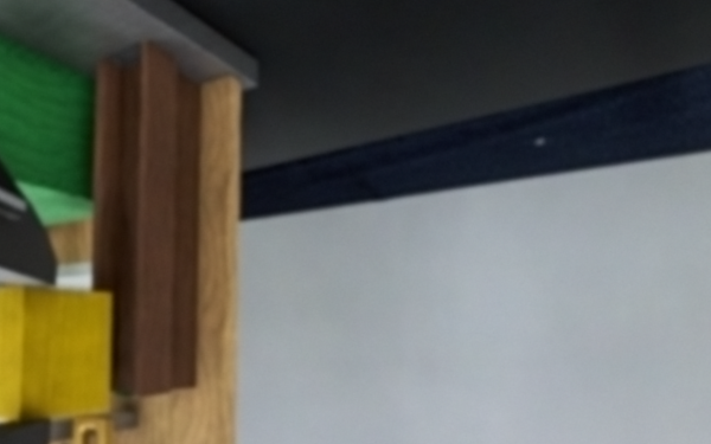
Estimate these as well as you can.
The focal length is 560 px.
Prompt: Report the depth value at the weight at pixel (52,336). Measure in m. No need to be exact.
Response: 0.17

Prompt: Which one is closer to the lens, point (243,162) or point (604,52), in this image?
Response: point (604,52)

Prompt: So which is further, point (83,154) or point (475,136)?
Response: point (475,136)

Prompt: From the camera, how far is point (591,441)? Measure in m. No need to be exact.
Response: 0.52

Prompt: what is distance of point (581,308) to the camera
Measure in m. No need to be exact.
Response: 0.55

Prompt: At what distance from the camera does point (555,44) appear? Measure in m. No need to be exact.
Response: 0.28

Prompt: If you measured straight from the weight at pixel (52,336) to point (581,308) with a ruler, what would you get? Measure in m. No need to be exact.
Response: 0.49

